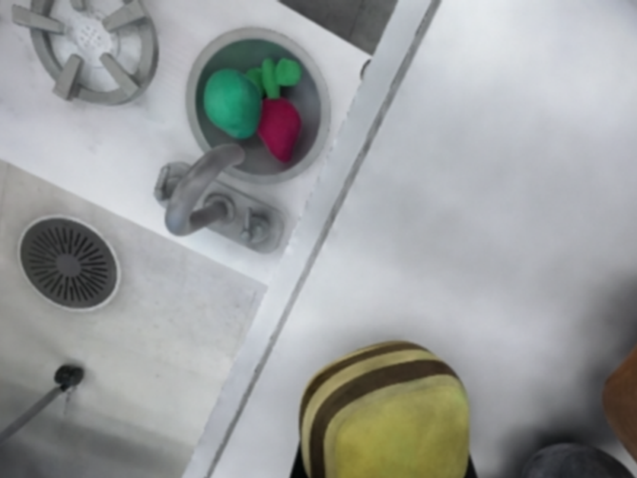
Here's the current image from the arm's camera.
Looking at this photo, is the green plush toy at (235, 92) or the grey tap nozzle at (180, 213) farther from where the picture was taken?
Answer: green plush toy
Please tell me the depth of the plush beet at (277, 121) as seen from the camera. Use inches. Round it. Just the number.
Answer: 19
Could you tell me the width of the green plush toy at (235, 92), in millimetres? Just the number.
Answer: 63
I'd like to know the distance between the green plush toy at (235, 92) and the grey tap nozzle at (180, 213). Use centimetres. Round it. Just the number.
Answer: 18
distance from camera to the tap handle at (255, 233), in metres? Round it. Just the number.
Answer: 0.47
